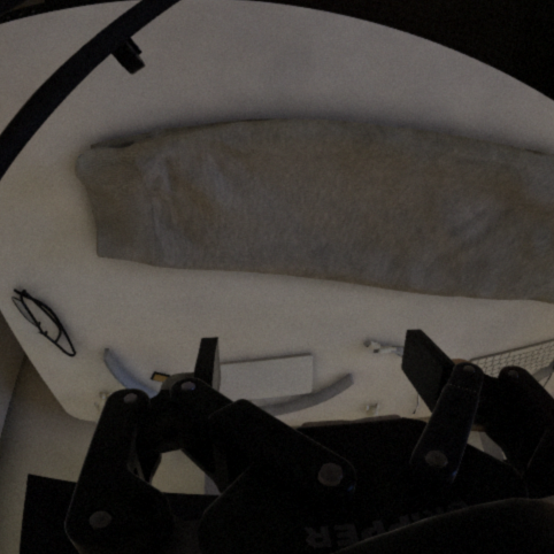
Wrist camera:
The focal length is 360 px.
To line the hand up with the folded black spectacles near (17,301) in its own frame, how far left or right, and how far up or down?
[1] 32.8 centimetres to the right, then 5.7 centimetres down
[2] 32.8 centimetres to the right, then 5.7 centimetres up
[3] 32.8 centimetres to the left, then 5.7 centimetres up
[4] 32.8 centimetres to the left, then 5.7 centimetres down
[4] 32.8 centimetres to the left, then 5.7 centimetres down
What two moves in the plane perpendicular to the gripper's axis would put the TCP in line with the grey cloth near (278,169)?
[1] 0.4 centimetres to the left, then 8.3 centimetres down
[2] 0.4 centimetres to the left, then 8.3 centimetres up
[2] 0.4 centimetres to the left, then 8.3 centimetres up
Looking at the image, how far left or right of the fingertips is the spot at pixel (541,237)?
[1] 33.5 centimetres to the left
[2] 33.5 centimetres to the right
[2] 33.5 centimetres to the right
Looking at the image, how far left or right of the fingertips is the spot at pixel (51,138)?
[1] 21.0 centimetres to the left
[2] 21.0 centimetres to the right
[1] 21.0 centimetres to the left
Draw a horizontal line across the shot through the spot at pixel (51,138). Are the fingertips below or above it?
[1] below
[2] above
[1] below
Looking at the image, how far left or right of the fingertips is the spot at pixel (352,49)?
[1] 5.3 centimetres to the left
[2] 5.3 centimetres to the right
[2] 5.3 centimetres to the right
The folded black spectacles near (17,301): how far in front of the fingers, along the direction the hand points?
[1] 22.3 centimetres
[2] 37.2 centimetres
[1] 22.3 centimetres
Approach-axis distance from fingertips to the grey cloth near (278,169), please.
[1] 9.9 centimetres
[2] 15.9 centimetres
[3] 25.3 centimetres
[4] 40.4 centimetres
[2] 15.9 centimetres
